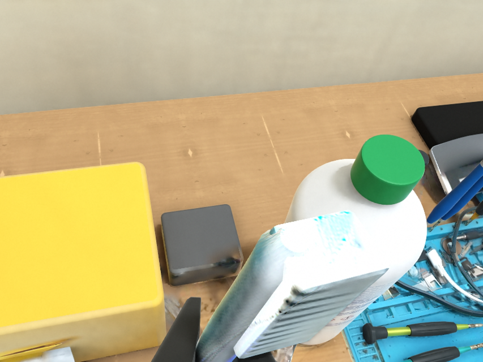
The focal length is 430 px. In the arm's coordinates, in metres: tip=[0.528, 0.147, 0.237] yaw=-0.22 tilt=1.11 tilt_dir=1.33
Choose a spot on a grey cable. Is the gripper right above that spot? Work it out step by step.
Grey cable: pixel (454, 242)
Going straight down, the gripper lands: below the picture
Gap right in the picture ≈ 0.260 m
Gap up in the picture ≈ 0.169 m
Picture right, in the arm's axes = (cos(yaw), sin(yaw)) = (cos(-0.22), sin(-0.22)) = (0.976, -0.218)
Picture up, in the arm's axes = (-sin(yaw), cos(yaw)) = (0.218, 0.976)
Move = gap right × picture right + gap up × picture up = 0.260 × (0.976, -0.218) + 0.169 × (0.218, 0.976) = (0.291, 0.108) m
Goal = tip + move = (0.528, 0.147) + (0.291, 0.108) = (0.819, 0.255) m
Length of the move = √(0.291² + 0.108²) = 0.310 m
Lined up (within 0.02 m)? 0.310 ≥ 0.02, so no
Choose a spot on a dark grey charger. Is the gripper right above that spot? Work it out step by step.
Dark grey charger: pixel (213, 248)
Going straight down, the gripper lands: below the picture
Gap right in the picture ≈ 0.012 m
Gap up in the picture ≈ 0.137 m
Picture right, in the arm's axes = (cos(yaw), sin(yaw)) = (cos(-0.22), sin(-0.22)) = (0.976, -0.218)
Picture up, in the arm's axes = (-sin(yaw), cos(yaw)) = (0.218, 0.976)
Move = gap right × picture right + gap up × picture up = 0.012 × (0.976, -0.218) + 0.137 × (0.218, 0.976) = (0.042, 0.131) m
Goal = tip + move = (0.528, 0.147) + (0.042, 0.131) = (0.570, 0.278) m
Length of the move = √(0.042² + 0.131²) = 0.138 m
Lined up (within 0.02 m)? 0.138 ≥ 0.02, so no
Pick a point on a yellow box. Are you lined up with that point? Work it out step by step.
Yellow box: pixel (98, 232)
Going straight down, the gripper lands: below the picture
Gap right in the picture ≈ -0.074 m
Gap up in the picture ≈ 0.108 m
Picture right, in the arm's axes = (cos(yaw), sin(yaw)) = (cos(-0.22), sin(-0.22)) = (0.976, -0.218)
Picture up, in the arm's axes = (-sin(yaw), cos(yaw)) = (0.218, 0.976)
Move = gap right × picture right + gap up × picture up = -0.074 × (0.976, -0.218) + 0.108 × (0.218, 0.976) = (-0.049, 0.122) m
Goal = tip + move = (0.528, 0.147) + (-0.049, 0.122) = (0.479, 0.269) m
Length of the move = √((-0.049)² + 0.122²) = 0.131 m
Lined up (within 0.02 m)? 0.131 ≥ 0.02, so no
